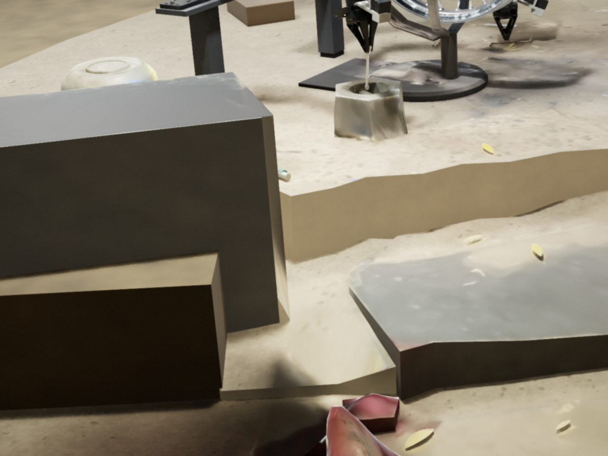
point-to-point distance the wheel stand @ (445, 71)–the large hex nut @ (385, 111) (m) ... 0.37
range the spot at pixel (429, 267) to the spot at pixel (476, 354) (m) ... 0.31
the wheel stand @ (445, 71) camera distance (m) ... 3.10
